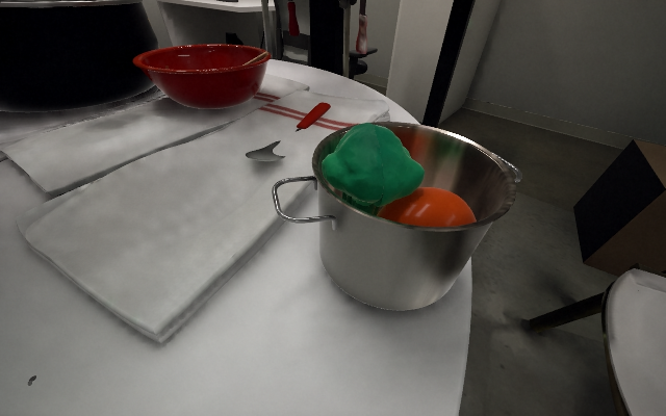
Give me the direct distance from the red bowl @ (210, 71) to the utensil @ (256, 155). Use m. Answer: 0.124
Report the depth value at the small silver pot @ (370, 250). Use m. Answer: 0.108
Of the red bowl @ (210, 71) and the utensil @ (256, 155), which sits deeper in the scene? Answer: red bowl
